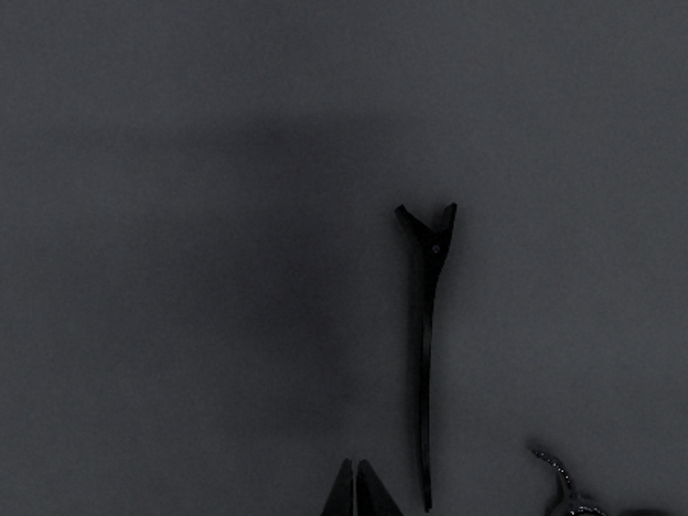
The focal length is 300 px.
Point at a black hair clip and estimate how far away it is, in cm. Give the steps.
Pixel: (434, 244)
Opposite edges: (425, 225), (425, 511)
Size in pixels = 511 − 225 = 286 px
True size ≈ 10.3 cm
Distance from the camera = focal length × true size ÷ size in pixels = 300 × 10.3 ÷ 286 = 10.8 cm
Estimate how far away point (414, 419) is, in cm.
11.4
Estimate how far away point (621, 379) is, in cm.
12.4
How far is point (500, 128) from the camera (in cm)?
13.9
